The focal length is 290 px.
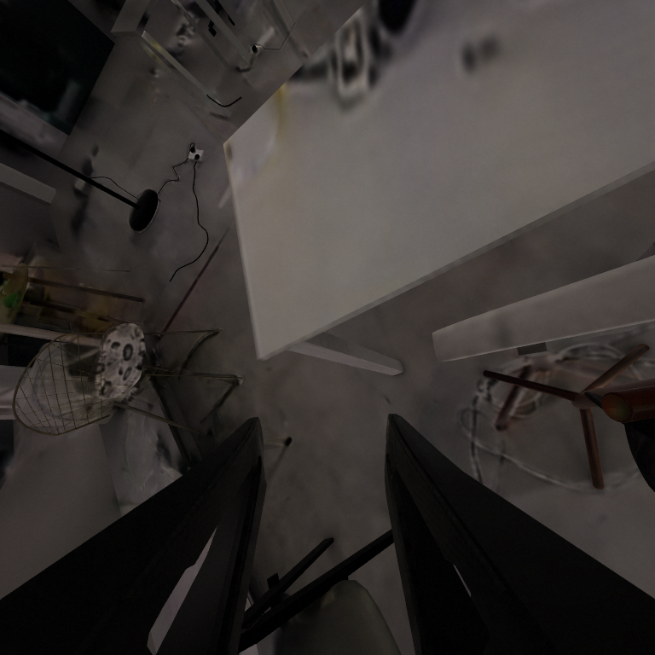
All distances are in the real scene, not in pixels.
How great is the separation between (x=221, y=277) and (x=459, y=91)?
171.4 cm

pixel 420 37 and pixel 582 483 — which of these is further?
pixel 582 483

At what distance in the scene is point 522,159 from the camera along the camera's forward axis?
0.351 metres

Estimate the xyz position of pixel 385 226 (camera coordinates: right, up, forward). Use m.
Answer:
(0.088, 0.153, 0.432)

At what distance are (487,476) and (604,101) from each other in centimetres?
94.8

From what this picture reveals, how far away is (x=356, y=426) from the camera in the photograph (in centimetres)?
116.7

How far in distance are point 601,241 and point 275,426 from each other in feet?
4.632

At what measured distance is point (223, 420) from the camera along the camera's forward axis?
1574 millimetres

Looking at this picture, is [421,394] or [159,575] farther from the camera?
[421,394]

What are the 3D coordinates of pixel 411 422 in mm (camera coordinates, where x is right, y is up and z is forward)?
(310, -351, 1058)

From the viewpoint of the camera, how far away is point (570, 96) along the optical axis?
33.9cm

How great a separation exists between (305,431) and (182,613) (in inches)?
50.61

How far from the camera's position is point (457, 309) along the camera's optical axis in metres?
1.063

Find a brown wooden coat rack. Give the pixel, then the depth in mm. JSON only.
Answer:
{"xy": [632, 402], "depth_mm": 169}

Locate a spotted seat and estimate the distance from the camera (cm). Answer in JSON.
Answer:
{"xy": [125, 353], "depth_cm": 133.0}

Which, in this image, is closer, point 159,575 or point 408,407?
point 159,575

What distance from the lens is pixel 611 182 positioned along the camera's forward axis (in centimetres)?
30.1

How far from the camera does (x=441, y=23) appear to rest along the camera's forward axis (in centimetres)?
46.3

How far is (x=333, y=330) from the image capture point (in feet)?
4.357
